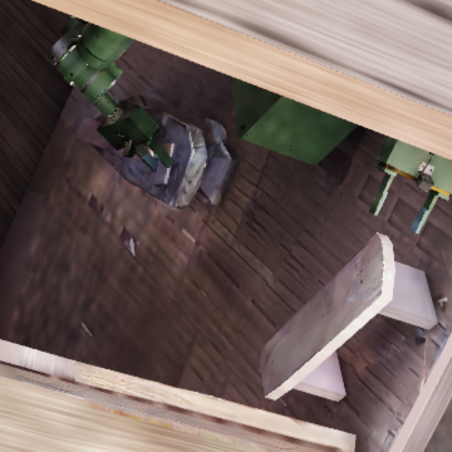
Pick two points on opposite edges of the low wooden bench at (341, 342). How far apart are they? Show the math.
Real size: about 32.9 cm
Edges: (295, 389), (416, 268)
Size in pixels = sqrt((416 - 295)^2 + (389 - 268)^2) = 171 px
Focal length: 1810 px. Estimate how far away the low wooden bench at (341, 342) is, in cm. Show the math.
Depth = focal length * real size / size in pixels = 1810 * 32.9 / 171 = 348.2 cm
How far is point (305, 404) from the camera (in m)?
3.635
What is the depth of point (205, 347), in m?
4.044
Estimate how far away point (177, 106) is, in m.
4.493
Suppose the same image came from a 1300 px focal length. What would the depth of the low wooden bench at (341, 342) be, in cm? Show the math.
Depth = focal length * real size / size in pixels = 1300 * 32.9 / 171 = 250.1 cm
